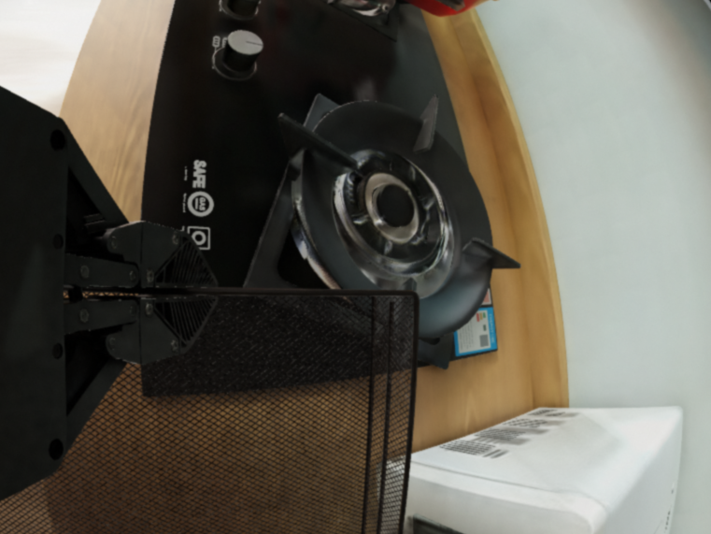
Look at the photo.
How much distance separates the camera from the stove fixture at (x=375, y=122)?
about 36.5 cm
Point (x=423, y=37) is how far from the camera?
about 53.7 cm
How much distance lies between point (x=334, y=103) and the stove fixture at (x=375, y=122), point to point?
about 6.1 cm
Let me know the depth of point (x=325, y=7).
about 43.5 cm
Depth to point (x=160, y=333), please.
about 13.1 cm
